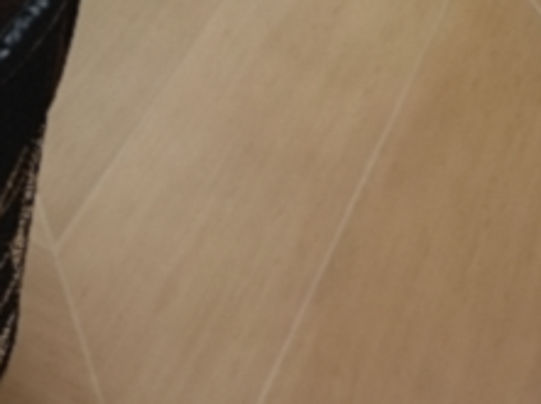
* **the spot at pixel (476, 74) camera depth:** 0.748 m
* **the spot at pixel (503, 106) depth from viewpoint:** 0.734 m
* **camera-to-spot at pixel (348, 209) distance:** 0.660 m
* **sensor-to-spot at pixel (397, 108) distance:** 0.716 m
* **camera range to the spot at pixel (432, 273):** 0.644 m
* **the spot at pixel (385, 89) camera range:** 0.725 m
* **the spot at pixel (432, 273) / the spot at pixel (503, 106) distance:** 0.154 m
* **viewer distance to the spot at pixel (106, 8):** 0.725 m
